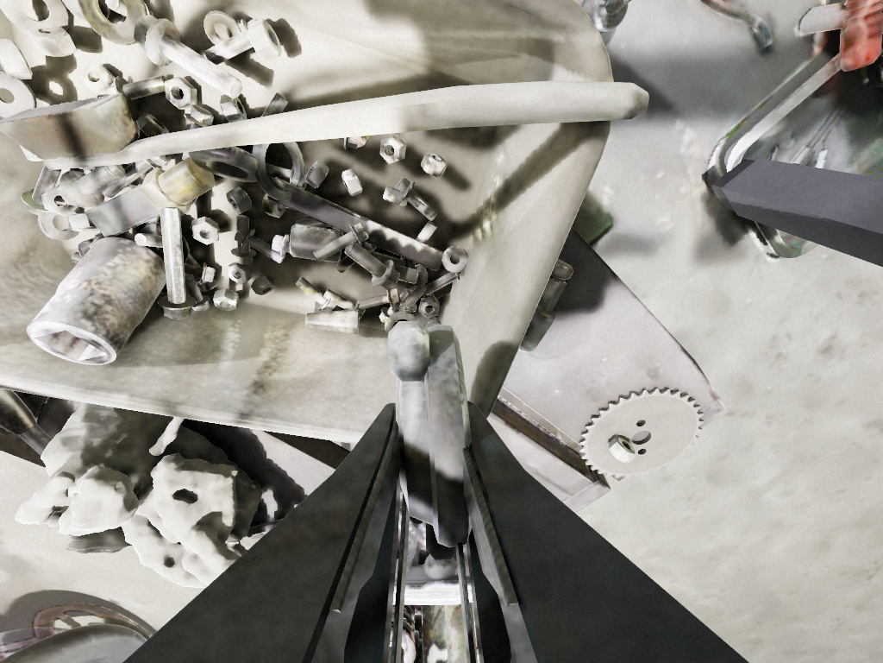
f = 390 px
How far from the camera would you say the sprocket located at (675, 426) is? I'd say 22.1 cm.
How far from the camera would you say the crumpled rag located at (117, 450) is? I'd say 16.9 cm.
How far from the camera would you say the socket is? I'd say 12.9 cm.
How far from the camera would you say the bolt located at (164, 51) is? I'd say 10.7 cm.
To line the hand up with the bolt located at (164, 51), how far left or right, and how far up or down? You'd go 7.0 cm left and 8.3 cm up.
Determine whether the gripper is lined up with the socket to a tolerance of 5 cm. nope
Which direction, left or right, aligns the end effector with the crumpled rag? Easy: left.
